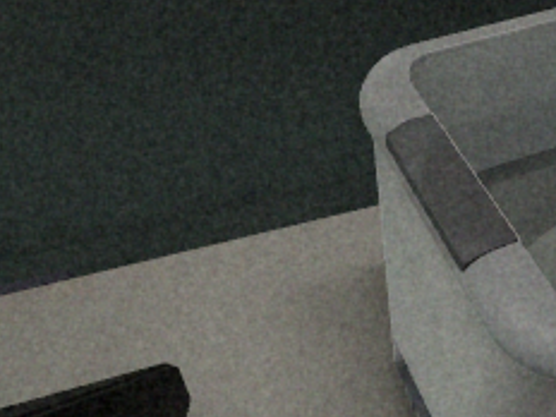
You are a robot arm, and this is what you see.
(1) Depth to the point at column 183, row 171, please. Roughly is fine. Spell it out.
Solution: one hundred eighty-four centimetres
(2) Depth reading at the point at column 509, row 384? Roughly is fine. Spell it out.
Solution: twenty centimetres
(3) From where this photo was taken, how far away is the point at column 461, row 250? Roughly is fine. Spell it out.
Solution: nineteen centimetres
